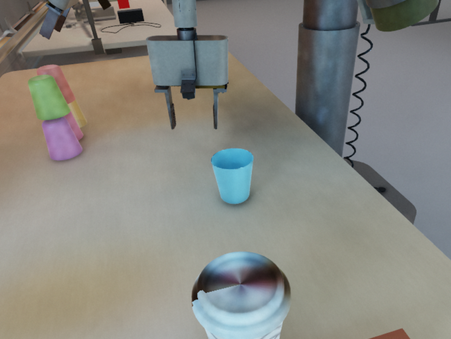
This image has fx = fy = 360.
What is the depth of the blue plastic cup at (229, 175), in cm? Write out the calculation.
Real size: about 10.1 cm
Endpoints: (227, 202), (233, 148)
Size in the image = sqrt((233 - 227)^2 + (202 - 148)^2) = 54 px
Depth = focal length * real size / size in the image = 360 * 10.1 / 54 = 67.3 cm
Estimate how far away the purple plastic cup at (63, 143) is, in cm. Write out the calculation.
Real size: about 9.4 cm
Endpoints: (57, 118), (67, 159)
Size in the image = sqrt((67 - 57)^2 + (159 - 118)^2) = 42 px
Depth = focal length * real size / size in the image = 360 * 9.4 / 42 = 80.6 cm
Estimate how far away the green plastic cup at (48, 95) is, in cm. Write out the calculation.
Real size: about 9.9 cm
Endpoints: (43, 74), (55, 118)
Size in the image = sqrt((55 - 43)^2 + (118 - 74)^2) = 46 px
Depth = focal length * real size / size in the image = 360 * 9.9 / 46 = 77.5 cm
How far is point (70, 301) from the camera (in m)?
0.501
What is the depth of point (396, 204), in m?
1.234
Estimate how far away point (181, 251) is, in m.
0.567
